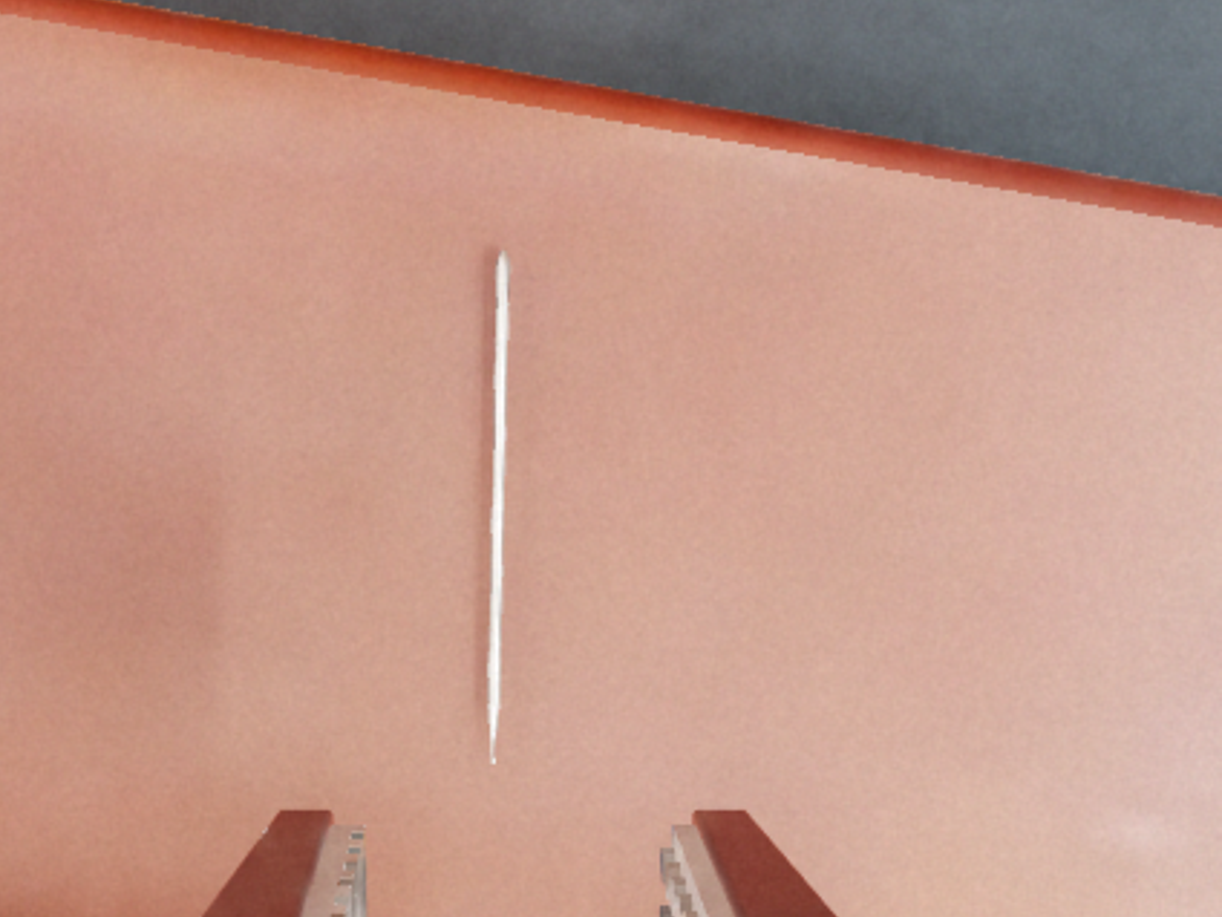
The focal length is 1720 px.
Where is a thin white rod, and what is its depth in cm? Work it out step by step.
Location: (502, 410)
Endpoints: (492, 760), (503, 251)
Span in the image = √((503 - 492)² + (760 - 251)²) = 509 px
True span ≈ 5.9 cm
Depth = focal length · true span / span in the image = 1720 · 5.9 / 509 = 19.9 cm
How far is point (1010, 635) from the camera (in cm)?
20.2
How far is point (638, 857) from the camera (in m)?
0.207
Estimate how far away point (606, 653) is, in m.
0.202
